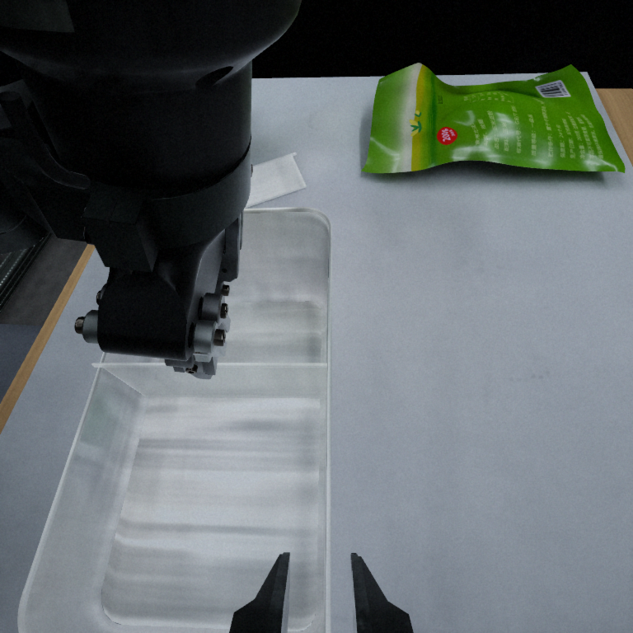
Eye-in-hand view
* **depth of the green plastic food bag located at <489, 120> (cm):** 35.9
* **deeper object, the plastic divider located at <247, 382> vs pixel <330, 98>:** pixel <330, 98>
* **pixel <203, 105> depth from viewpoint (cm):** 8.0
* **pixel <173, 213> camera distance (cm):** 9.5
* **closer to viewer pixel <425, 375> vs pixel <283, 49>:** pixel <425, 375>
